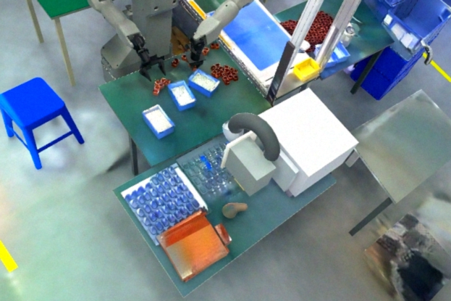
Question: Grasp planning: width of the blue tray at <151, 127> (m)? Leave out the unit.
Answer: 0.11

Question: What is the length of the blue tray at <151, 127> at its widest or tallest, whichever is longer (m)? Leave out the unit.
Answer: 0.17

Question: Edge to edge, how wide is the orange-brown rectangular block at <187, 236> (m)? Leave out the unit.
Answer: 0.30

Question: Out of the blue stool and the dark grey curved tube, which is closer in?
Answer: dark grey curved tube

